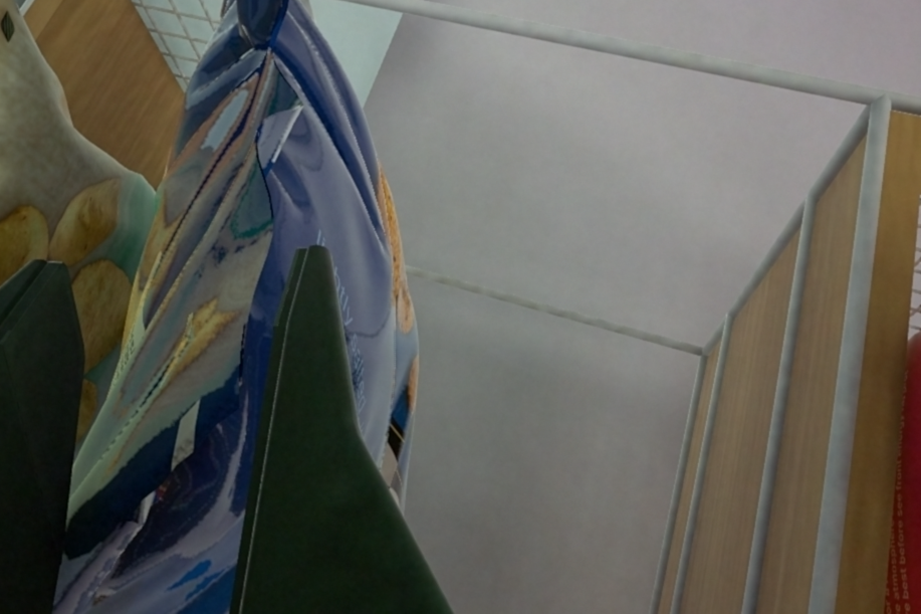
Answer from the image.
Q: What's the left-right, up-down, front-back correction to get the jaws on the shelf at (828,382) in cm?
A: Right: 11.7 cm; down: 6.6 cm; forward: 7.9 cm.
